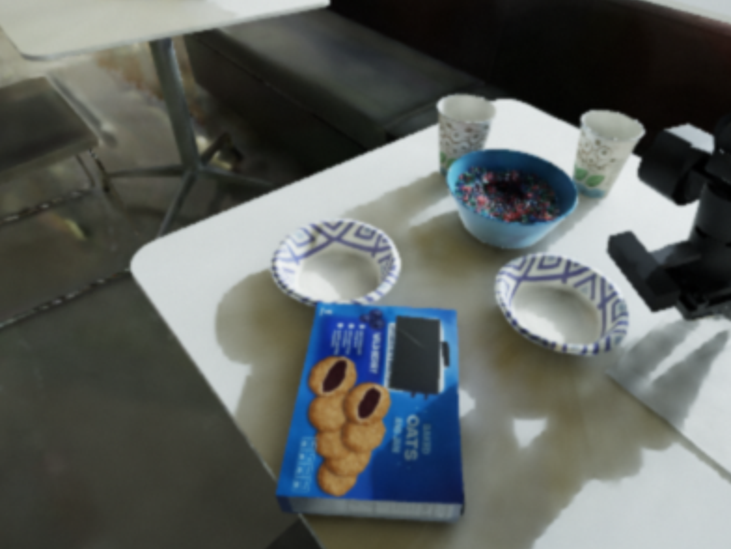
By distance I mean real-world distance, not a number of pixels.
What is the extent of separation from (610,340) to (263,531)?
93.1cm

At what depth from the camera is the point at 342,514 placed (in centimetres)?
43.6

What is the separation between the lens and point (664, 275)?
47.5cm

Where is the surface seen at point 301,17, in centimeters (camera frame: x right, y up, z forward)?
(-25.7, 104.7, 202.1)

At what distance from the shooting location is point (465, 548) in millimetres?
419

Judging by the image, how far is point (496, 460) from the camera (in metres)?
0.47

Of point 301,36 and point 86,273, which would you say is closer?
point 86,273

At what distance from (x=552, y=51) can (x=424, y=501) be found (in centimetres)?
138.9

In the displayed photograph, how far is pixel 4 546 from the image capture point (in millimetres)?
1166

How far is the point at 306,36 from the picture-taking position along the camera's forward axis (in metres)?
1.88

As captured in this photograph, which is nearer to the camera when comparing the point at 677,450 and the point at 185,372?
the point at 677,450

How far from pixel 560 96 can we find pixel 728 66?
1.451 ft

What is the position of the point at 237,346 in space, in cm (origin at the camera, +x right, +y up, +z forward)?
(-13.2, -7.3, 56.0)

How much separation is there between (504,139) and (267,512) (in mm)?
943

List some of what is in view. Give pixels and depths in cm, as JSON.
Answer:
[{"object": "blue snack box", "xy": [388, 400], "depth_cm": 46.4}, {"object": "white paper towel", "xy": [730, 402], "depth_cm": 50.0}, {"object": "blue bowl", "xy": [510, 238], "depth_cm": 63.5}]

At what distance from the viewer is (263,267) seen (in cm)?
64.3

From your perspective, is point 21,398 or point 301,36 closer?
point 21,398

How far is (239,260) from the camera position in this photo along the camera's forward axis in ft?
2.14
